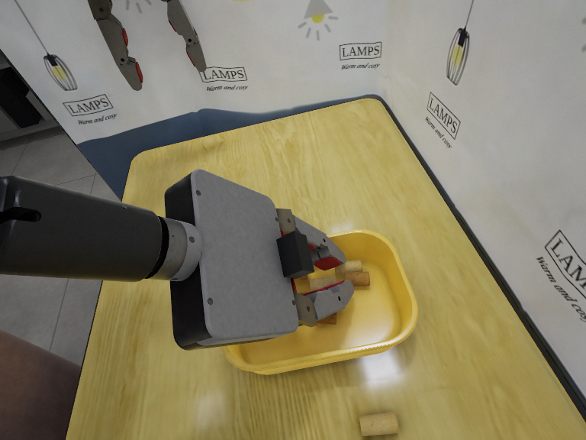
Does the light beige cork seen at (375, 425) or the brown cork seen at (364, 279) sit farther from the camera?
the brown cork
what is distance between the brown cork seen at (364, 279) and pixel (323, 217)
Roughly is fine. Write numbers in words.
fifteen centimetres
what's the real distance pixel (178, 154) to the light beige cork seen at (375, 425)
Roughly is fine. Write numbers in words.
sixty-six centimetres
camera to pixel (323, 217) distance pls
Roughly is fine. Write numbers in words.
fifty-nine centimetres
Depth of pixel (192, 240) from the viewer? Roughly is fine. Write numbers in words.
twenty-five centimetres
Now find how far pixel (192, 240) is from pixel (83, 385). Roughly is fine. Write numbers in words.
thirty-seven centimetres
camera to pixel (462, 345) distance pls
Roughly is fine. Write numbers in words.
forty-two centimetres
